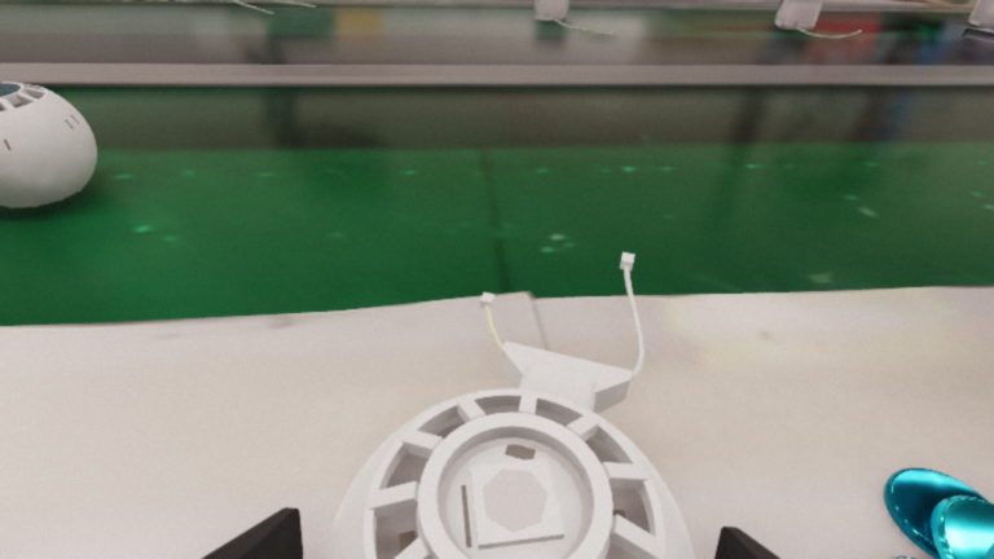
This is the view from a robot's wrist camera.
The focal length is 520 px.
Work out how the tool tip must move in its own frame to touch the spot at column 558, row 418. Use inches.
0.4 inches to the right, then 0.9 inches up, then 0.4 inches forward
The shiny disc at column 911, row 501 is how far from the camera? Use inches.
roughly 5.3 inches
Am I, at my fingertips, closer than 1 inch to the spot at column 558, row 361?
no
how far is the shiny disc at column 911, row 501 off the gripper centerline, left or right? Use inches.
4.1 inches to the right
Tell me which way, left or right, the TCP should go for the spot at column 77, row 177.
left
